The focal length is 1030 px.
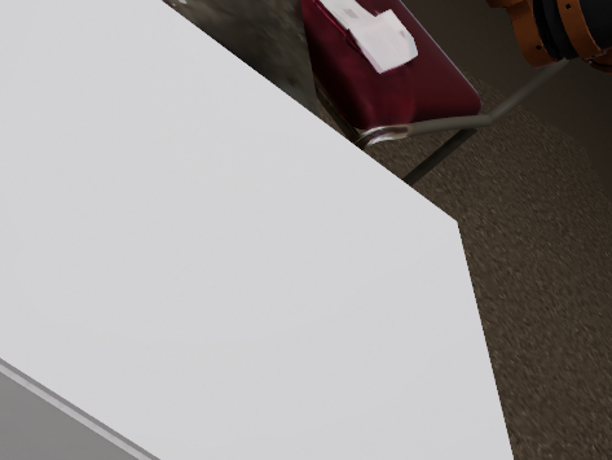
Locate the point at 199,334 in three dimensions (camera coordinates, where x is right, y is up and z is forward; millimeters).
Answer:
(-15, -15, 146)

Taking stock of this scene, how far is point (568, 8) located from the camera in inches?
31.87

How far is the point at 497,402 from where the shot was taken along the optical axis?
193 mm

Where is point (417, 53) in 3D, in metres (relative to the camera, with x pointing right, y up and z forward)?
(0.182, 0.290, 1.712)

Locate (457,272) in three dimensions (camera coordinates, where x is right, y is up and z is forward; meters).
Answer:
(0.031, -0.009, 0.221)

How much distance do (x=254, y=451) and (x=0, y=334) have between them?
3.8cm

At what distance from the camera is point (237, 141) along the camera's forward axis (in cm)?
19.4

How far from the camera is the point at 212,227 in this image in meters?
0.168

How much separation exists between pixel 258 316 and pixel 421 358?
38mm

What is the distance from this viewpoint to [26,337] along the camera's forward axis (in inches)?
4.80

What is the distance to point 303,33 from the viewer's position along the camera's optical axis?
0.929 meters

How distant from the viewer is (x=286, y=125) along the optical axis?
0.215 metres

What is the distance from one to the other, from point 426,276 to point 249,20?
0.691 meters

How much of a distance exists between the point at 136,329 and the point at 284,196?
0.061m

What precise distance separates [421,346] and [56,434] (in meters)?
0.082

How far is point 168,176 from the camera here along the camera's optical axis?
169 mm

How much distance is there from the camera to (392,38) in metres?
1.683

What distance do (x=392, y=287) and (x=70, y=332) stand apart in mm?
82
